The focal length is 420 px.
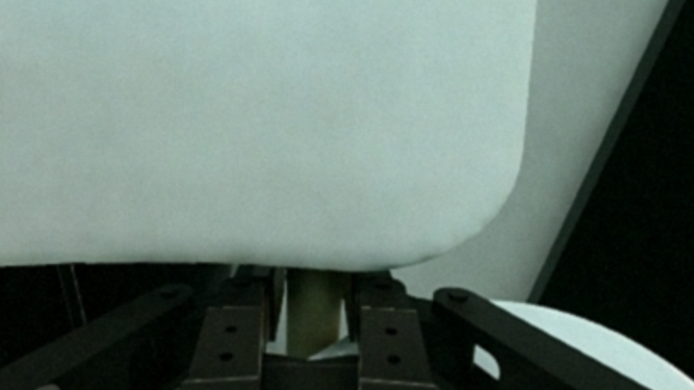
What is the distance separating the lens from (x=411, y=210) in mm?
111

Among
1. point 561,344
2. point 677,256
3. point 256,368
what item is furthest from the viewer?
point 677,256

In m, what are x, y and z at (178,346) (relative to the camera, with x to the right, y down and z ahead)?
(-0.044, 0.039, 0.102)

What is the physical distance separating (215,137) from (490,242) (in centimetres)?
57.6

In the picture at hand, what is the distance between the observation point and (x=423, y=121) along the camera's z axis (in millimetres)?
106

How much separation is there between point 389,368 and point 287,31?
0.07m

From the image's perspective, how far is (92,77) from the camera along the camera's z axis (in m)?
0.09

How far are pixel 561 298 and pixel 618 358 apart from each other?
477 mm

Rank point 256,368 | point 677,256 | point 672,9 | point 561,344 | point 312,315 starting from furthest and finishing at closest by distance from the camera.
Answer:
point 677,256
point 672,9
point 312,315
point 561,344
point 256,368

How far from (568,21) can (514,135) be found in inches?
18.59

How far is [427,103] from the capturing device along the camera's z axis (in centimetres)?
10.5

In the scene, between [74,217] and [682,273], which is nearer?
[74,217]

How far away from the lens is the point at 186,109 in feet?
0.30

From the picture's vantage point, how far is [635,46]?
505 millimetres

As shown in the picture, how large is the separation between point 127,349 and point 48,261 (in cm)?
2.9

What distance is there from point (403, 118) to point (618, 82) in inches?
20.43

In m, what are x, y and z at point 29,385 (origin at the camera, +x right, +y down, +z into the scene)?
(-0.058, 0.035, 0.069)

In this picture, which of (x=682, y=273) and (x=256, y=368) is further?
(x=682, y=273)

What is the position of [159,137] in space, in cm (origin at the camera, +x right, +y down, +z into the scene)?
(-4.4, -1.3, 9.2)

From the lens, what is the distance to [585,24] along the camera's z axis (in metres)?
0.50

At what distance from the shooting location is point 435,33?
0.10 metres

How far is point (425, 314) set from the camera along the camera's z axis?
0.363 feet

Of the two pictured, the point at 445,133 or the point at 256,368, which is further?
the point at 445,133
